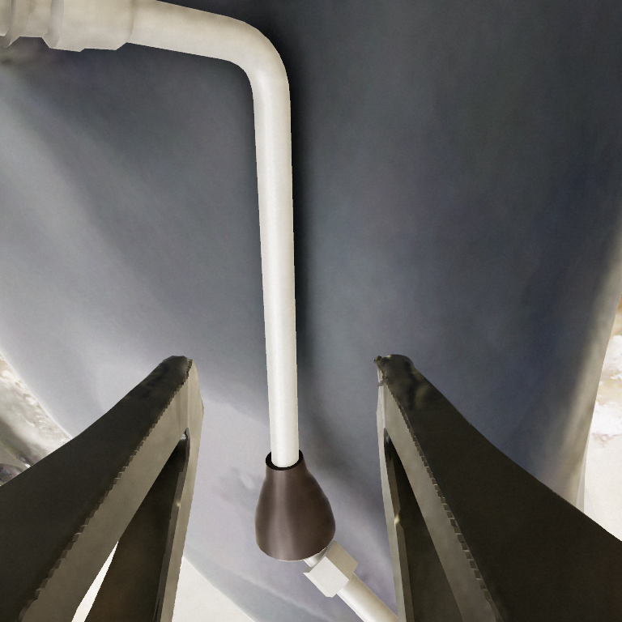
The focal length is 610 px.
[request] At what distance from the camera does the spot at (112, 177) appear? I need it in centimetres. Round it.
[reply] 18 centimetres.
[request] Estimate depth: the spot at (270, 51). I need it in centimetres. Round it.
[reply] 14 centimetres.
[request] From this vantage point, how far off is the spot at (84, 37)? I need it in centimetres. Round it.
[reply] 11 centimetres.
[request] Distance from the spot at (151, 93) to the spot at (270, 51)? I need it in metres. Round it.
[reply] 0.04 metres.
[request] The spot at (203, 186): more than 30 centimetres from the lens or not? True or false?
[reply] False.
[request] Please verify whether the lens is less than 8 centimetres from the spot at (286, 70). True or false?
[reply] False.
